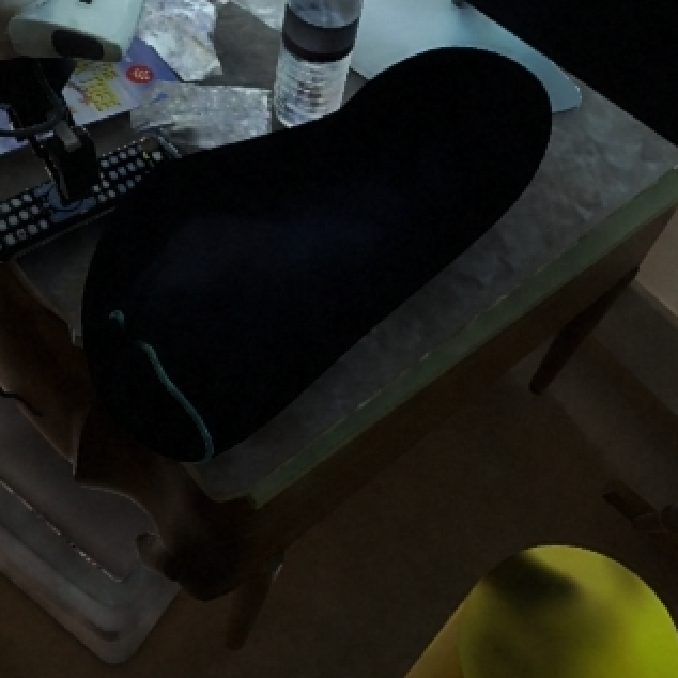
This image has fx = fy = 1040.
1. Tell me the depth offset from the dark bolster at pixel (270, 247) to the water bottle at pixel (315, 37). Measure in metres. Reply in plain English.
Relative to the dark bolster at pixel (270, 247), the water bottle at pixel (315, 37) is further back by 0.161 m.
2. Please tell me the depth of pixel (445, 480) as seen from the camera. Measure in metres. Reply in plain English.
In this image, the depth of pixel (445, 480) is roughly 1.409 m.
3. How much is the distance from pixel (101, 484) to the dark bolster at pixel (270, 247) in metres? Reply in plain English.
The direct distance between pixel (101, 484) and the dark bolster at pixel (270, 247) works out to 0.395 m.
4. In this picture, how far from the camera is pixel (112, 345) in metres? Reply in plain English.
The estimated depth of pixel (112, 345) from the camera is 0.650 m.
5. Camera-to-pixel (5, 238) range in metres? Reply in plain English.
The distance from the camera to pixel (5, 238) comes out to 0.798 m.
